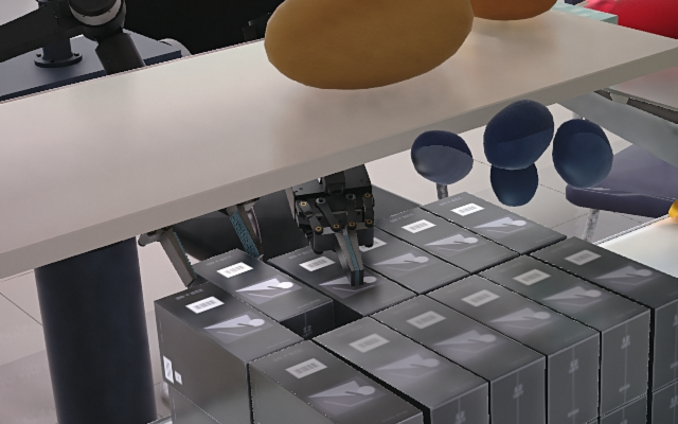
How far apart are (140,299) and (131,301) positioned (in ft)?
0.091

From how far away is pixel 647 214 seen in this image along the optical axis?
10.456ft

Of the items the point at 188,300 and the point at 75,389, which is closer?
the point at 188,300

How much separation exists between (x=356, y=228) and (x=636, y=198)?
173.2 cm

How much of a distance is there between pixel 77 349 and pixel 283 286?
64.5 cm

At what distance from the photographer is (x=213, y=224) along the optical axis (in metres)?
3.042

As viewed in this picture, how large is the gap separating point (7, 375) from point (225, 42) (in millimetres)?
993

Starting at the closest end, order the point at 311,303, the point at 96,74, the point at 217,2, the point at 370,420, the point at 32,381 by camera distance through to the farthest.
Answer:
the point at 370,420
the point at 311,303
the point at 96,74
the point at 217,2
the point at 32,381

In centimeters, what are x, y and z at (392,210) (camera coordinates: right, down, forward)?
(11.6, -0.3, 305.7)

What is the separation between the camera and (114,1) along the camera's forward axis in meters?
1.614

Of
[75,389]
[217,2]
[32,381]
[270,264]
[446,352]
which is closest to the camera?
[446,352]

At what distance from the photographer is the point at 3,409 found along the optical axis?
329.3 centimetres

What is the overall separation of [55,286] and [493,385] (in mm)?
915

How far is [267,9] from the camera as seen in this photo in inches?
127.44

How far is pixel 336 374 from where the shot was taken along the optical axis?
1372mm

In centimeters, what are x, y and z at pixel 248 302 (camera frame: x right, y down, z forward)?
(-9.8, 9.8, 152.7)

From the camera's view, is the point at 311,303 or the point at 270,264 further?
the point at 270,264

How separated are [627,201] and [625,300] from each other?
175.7 cm

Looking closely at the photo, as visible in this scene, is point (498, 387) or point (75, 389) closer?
point (498, 387)

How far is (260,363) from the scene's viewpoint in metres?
1.401

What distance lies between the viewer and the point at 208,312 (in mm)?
1511

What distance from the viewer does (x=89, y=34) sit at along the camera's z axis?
1660mm

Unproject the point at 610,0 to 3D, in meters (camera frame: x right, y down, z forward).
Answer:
(0.352, -0.274, 1.824)
